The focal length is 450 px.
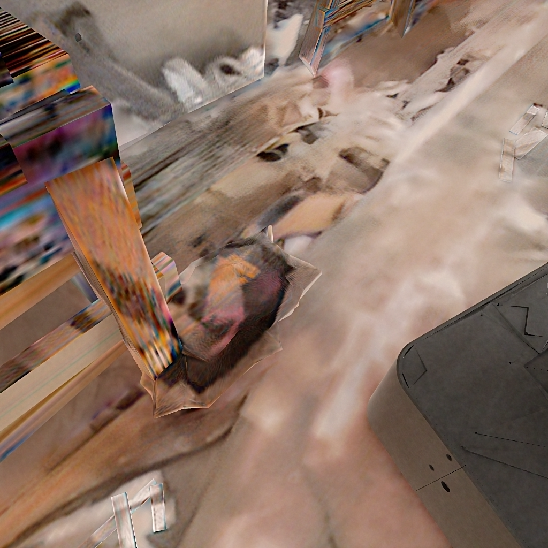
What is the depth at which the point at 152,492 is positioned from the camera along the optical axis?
681 mm

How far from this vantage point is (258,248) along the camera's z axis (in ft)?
2.52

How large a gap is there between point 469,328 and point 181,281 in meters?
0.44

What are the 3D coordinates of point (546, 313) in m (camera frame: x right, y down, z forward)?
(0.380, 0.056, 0.629)

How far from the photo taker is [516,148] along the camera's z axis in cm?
117.7

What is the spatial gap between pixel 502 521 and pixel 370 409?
0.25 metres

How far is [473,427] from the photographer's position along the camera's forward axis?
539 mm

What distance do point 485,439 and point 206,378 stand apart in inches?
14.47

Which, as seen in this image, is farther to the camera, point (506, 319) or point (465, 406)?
point (506, 319)

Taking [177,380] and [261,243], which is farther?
[261,243]

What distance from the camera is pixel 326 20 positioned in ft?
3.83

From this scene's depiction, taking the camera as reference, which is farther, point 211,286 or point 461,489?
point 211,286

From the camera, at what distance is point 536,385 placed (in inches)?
22.53

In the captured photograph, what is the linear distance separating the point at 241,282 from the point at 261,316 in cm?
6.9

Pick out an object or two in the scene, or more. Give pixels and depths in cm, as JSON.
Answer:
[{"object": "dark bag", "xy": [221, 339], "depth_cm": 67.7}, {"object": "wooden sawhorse", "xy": [315, 40], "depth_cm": 122.0}, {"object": "pale flat strips", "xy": [122, 502], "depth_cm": 66.5}, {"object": "pale flat strip", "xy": [518, 125], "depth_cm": 123.0}]

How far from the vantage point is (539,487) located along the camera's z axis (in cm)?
50.6

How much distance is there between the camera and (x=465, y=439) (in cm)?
53.3

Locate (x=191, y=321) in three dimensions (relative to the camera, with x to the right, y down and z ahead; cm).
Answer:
(-12.7, 7.2, 68.9)
